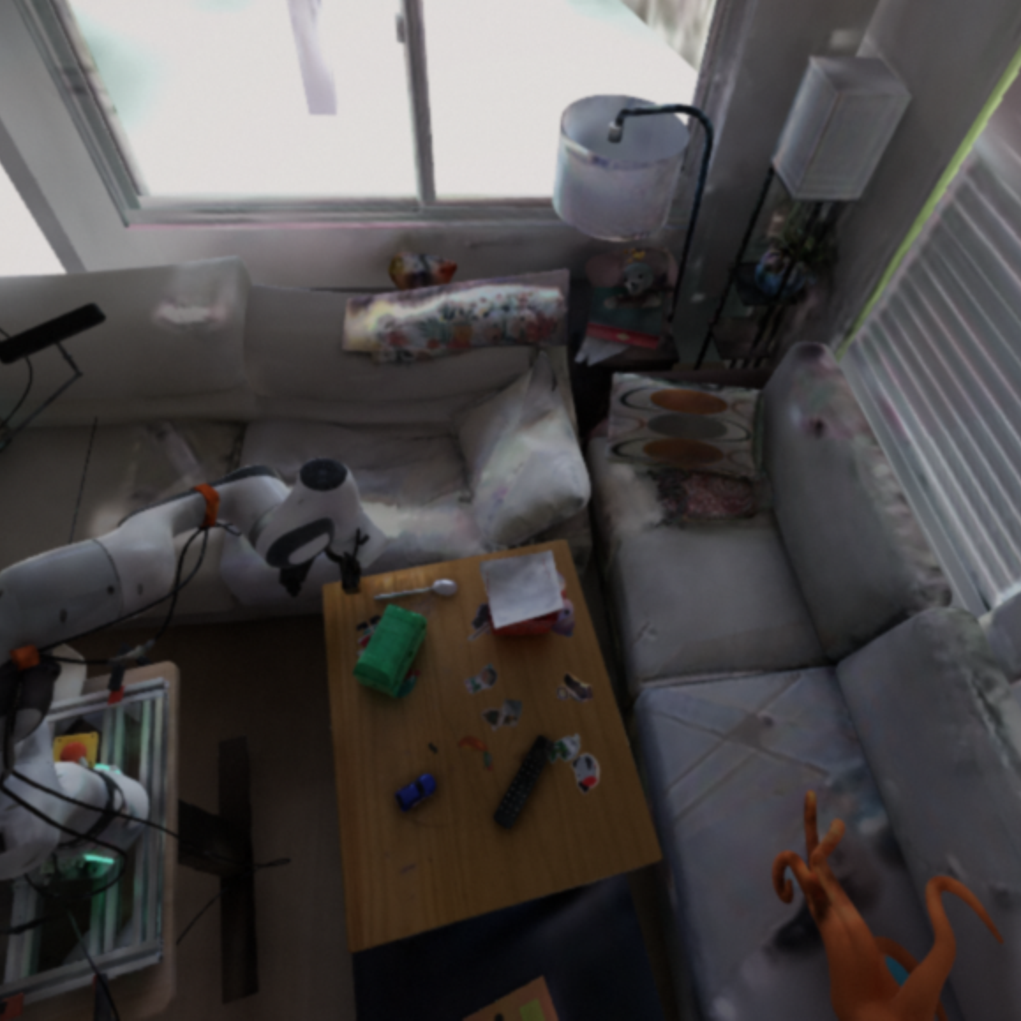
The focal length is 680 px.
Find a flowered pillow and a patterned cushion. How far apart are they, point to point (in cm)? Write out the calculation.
Flowered pillow: pixel (505, 302), depth ~ 214.3 cm
Patterned cushion: pixel (686, 422), depth ~ 209.6 cm
Gap across the image ~ 67.4 cm
Depth gap = 214.3 - 209.6 = 4.7 cm
Distance = sqrt(gap across the image**2 + depth gap**2) = sqrt(67.4**2 + 4.7**2) = 67.6 cm
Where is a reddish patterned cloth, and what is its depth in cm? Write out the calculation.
Position in the image: (730, 503)
Opposite edges: (654, 499), (773, 488)
Size in the image = sqrt((773 - 654)**2 + (499 - 488)**2) = 120 px
Real size ~ 38.0 cm
Depth = focal length * real size / size in the image = 680 * 38.0 / 120 = 215.3 cm
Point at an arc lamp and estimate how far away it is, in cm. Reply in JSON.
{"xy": [625, 133], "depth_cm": 206.2}
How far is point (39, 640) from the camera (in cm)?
77.7
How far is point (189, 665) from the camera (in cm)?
214.3
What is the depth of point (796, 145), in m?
2.003
